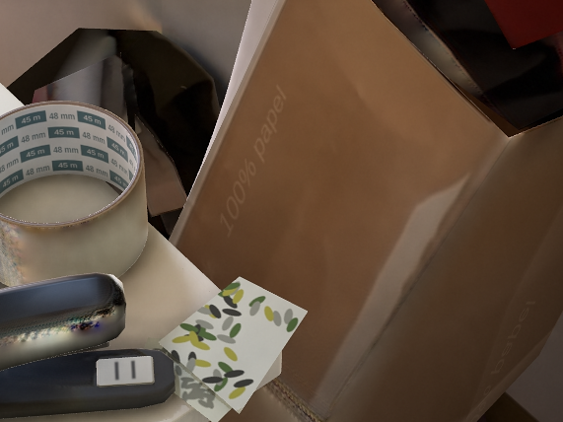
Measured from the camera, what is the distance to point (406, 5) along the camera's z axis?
0.807m

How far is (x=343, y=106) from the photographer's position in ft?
2.613

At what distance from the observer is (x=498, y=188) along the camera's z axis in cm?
75.5

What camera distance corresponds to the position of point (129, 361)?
681mm

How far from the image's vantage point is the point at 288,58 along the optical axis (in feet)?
2.683

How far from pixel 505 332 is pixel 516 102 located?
8.36 inches

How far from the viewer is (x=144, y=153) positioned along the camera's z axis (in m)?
1.350

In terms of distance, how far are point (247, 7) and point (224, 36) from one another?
0.062 m

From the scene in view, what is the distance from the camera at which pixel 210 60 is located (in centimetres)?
140.5

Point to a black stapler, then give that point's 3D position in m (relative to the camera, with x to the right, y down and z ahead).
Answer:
[0, 356], at (-0.113, 0.058, 0.637)

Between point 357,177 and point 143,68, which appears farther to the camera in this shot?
point 143,68

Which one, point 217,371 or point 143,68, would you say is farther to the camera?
point 143,68

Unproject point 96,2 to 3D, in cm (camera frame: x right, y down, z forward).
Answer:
(-17.9, -20.1, 153.1)

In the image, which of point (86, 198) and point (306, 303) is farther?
point (306, 303)

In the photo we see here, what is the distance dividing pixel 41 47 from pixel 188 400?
106.3 cm

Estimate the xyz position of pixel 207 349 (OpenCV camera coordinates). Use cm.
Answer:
(-3.2, 6.0, 69.4)

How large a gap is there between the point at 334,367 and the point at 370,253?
7.8 centimetres

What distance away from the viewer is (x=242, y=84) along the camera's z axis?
0.847 meters
